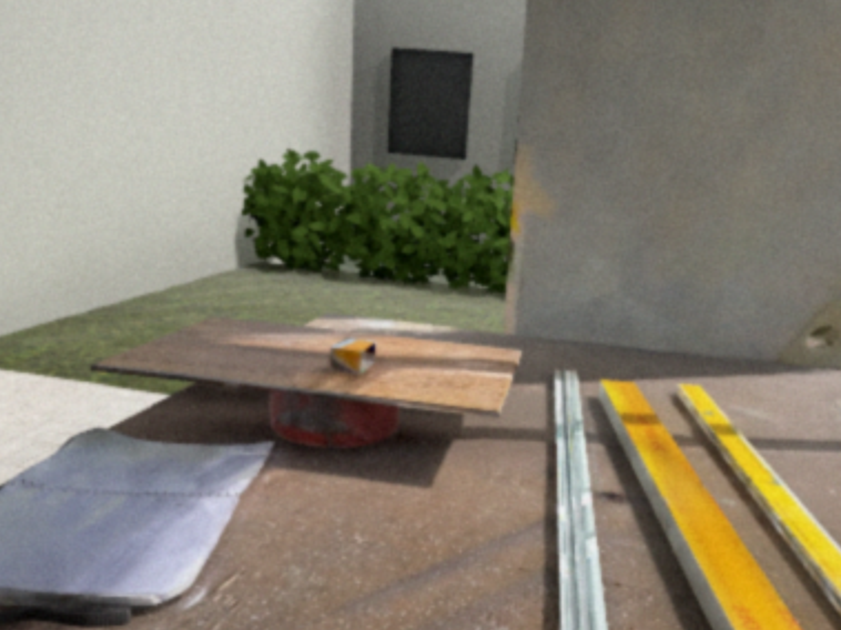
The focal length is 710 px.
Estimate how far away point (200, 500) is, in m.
0.620
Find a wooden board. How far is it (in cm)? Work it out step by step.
Pixel: (245, 347)
Opposite edges: (146, 342), (510, 384)
Size in pixels = sqrt((510 - 146)^2 + (384 - 342)^2) = 366 px
True size ≈ 42.4 cm
Distance = focal length * true size / size in pixels = 710 * 42.4 / 366 = 82.3 cm
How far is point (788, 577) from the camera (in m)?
0.611
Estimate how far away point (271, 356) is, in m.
0.817
